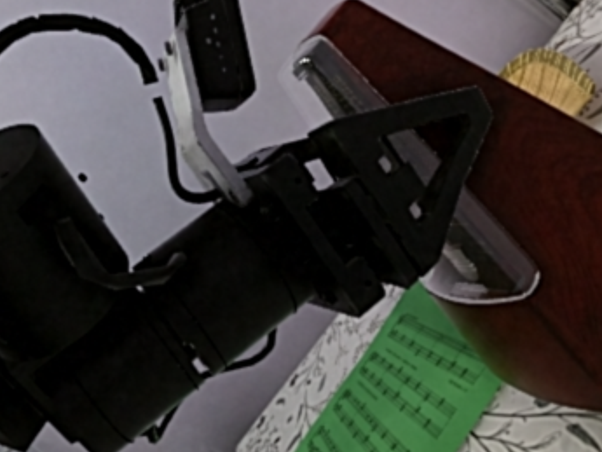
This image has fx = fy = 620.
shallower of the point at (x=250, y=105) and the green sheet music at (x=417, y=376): the green sheet music at (x=417, y=376)
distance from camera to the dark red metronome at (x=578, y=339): 26.6 centimeters
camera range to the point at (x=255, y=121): 77.5 centimeters
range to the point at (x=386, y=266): 23.6 centimeters
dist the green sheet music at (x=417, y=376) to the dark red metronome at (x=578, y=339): 24.1 centimeters
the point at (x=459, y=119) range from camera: 26.5 centimeters
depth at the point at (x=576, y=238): 27.0 centimeters
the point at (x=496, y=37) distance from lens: 80.5 centimeters
